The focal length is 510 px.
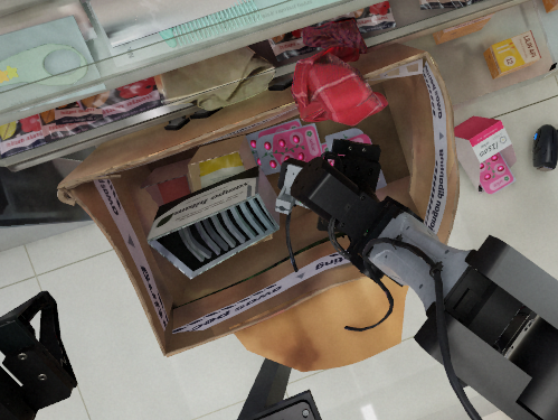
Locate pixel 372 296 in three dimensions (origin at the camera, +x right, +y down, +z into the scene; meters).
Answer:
(0.129, 0.114, 0.673)

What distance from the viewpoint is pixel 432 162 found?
0.658 meters

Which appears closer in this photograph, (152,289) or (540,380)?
(540,380)

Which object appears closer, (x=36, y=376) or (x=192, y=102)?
(x=36, y=376)

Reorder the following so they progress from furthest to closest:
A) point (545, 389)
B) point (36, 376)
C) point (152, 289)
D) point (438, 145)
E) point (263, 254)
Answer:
point (263, 254)
point (152, 289)
point (438, 145)
point (36, 376)
point (545, 389)

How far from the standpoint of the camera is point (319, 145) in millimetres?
973

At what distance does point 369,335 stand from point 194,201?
363 mm

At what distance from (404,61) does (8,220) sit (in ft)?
2.044

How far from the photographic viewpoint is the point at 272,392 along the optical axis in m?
0.869

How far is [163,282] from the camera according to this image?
0.790m

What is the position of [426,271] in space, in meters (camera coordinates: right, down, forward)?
(0.119, 0.049, 0.392)

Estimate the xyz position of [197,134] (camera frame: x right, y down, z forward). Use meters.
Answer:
(-0.085, -0.085, 0.608)

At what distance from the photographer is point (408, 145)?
2.808ft

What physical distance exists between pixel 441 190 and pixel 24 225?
0.642 m

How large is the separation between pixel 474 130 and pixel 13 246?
97.1 centimetres

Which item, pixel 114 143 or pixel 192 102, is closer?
pixel 192 102

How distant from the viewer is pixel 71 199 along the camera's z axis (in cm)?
62.3

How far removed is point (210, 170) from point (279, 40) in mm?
273

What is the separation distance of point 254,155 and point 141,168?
0.644ft

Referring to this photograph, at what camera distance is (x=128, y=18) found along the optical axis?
48.8cm

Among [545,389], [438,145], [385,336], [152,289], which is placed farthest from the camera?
[152,289]

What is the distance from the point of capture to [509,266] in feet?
1.040

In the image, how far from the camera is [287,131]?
96.6cm
